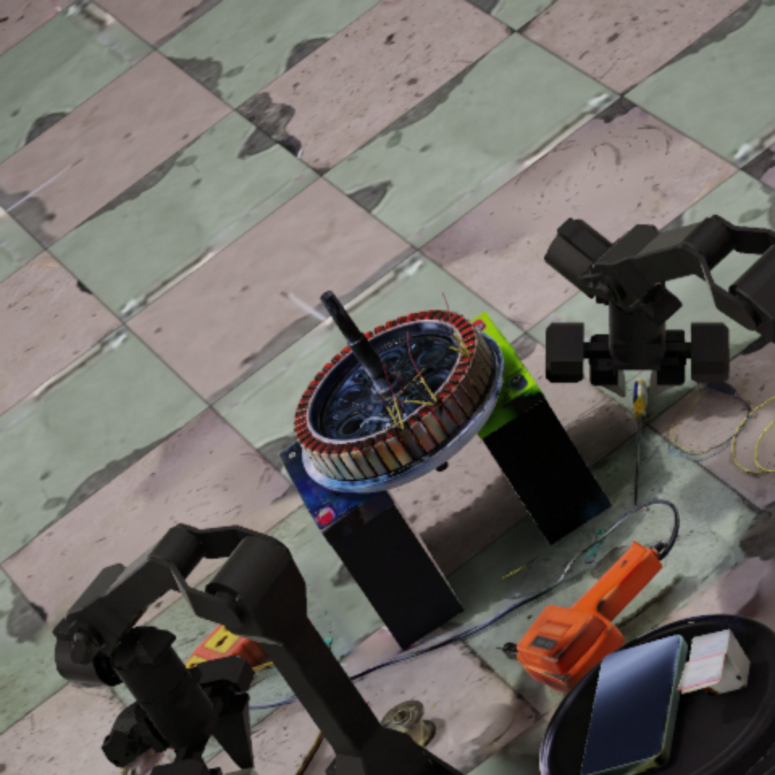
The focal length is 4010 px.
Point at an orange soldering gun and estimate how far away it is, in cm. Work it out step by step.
Position in the image: (548, 643)
Edges: (528, 673), (661, 564)
Size in pixels = sqrt((661 - 528)^2 + (673 - 564)^2) = 172 px
Actual size: about 16.8 cm
Distance from the camera = focal length * actual size / size in pixels = 4010 * 16.8 / 172 = 391.7 cm
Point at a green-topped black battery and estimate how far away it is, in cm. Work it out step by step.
Position in the image: (561, 488)
Edges: (486, 448), (550, 407)
Size in pixels = sqrt((550 - 486)^2 + (448 - 407)^2) = 76 px
Actual size: about 7.6 cm
Distance from the camera = focal length * actual size / size in pixels = 4010 * 7.6 / 76 = 401.0 cm
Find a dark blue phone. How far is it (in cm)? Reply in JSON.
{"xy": [636, 698], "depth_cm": 357.0}
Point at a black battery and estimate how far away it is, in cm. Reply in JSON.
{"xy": [372, 548], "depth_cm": 399.0}
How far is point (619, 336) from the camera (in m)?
4.024
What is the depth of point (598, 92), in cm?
473.3
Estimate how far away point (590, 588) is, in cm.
398.0
